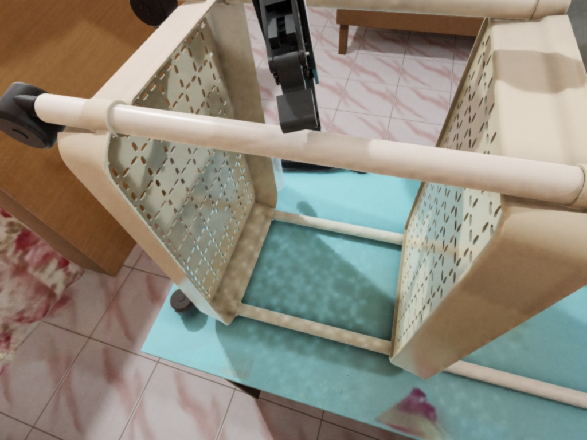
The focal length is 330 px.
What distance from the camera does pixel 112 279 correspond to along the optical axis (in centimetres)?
140.4

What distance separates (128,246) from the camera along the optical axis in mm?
1449

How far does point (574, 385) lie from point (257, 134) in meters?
0.554

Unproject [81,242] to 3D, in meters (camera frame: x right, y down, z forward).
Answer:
(-0.774, 0.083, 1.216)

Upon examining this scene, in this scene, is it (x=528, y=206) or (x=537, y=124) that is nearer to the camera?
(x=528, y=206)

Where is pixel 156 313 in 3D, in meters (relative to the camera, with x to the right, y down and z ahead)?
(-0.540, 0.368, 1.307)

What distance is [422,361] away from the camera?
38.4cm

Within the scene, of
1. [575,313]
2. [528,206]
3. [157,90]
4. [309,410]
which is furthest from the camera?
[309,410]

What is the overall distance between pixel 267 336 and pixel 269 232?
19.1 centimetres

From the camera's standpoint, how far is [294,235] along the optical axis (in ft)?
2.025

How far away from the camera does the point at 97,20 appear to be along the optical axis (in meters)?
1.103

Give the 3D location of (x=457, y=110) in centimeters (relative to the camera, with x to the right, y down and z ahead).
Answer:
(17.7, -11.9, 36.0)

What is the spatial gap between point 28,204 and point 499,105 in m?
1.224

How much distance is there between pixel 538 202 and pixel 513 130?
5.3cm

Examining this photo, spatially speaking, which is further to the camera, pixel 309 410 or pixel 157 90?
pixel 309 410

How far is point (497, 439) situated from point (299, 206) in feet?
1.499

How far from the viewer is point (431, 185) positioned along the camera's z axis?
1.409 ft

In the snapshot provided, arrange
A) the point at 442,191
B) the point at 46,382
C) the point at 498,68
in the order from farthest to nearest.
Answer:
1. the point at 46,382
2. the point at 442,191
3. the point at 498,68

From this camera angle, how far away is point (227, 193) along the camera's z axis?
50.7cm

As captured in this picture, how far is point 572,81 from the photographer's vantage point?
208 mm

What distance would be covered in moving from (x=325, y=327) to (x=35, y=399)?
1248 millimetres

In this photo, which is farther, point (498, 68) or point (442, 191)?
point (442, 191)

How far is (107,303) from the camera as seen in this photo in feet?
4.412
